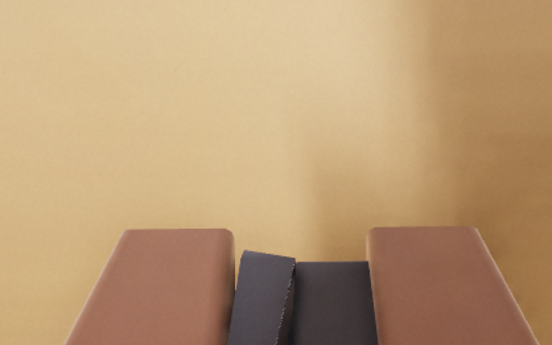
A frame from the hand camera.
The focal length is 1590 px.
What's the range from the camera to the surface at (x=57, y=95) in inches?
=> 4.1 in
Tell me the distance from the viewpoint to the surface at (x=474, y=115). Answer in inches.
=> 4.1 in
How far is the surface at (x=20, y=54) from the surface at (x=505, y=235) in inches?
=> 1.3 in
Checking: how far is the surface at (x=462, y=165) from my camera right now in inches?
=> 4.1 in
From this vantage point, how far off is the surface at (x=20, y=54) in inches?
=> 4.0 in
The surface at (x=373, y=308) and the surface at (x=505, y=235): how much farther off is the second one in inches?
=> 2.1 in
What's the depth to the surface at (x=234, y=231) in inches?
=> 4.2 in
